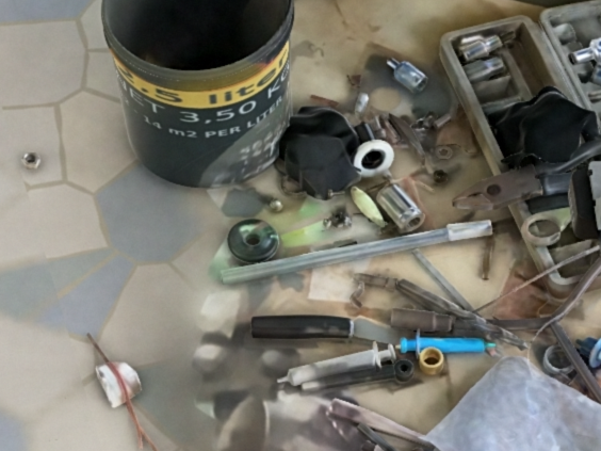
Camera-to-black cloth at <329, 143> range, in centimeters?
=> 196 cm.
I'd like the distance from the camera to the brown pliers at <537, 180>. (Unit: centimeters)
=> 193 cm.
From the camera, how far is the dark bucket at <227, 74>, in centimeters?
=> 185 cm.
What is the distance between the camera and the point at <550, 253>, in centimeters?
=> 192 cm.
